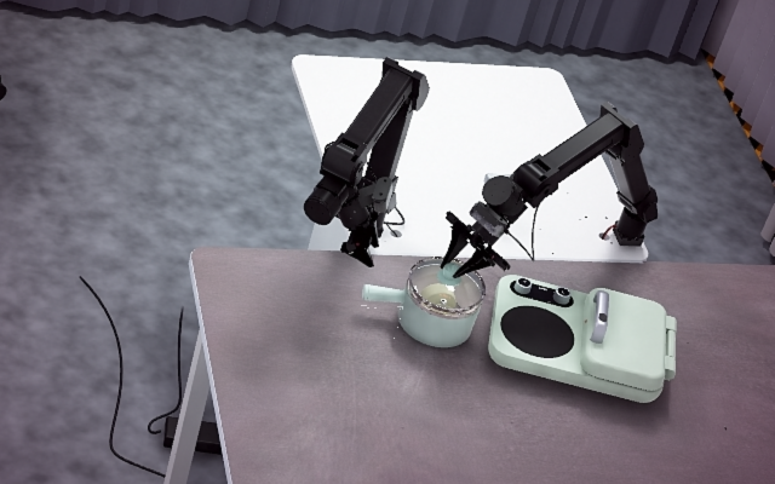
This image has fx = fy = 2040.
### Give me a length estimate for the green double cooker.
approximately 0.38 metres

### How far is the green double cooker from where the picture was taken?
approximately 4.09 metres

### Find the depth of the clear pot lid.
approximately 4.06 metres

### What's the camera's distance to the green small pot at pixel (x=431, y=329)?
approximately 4.05 metres

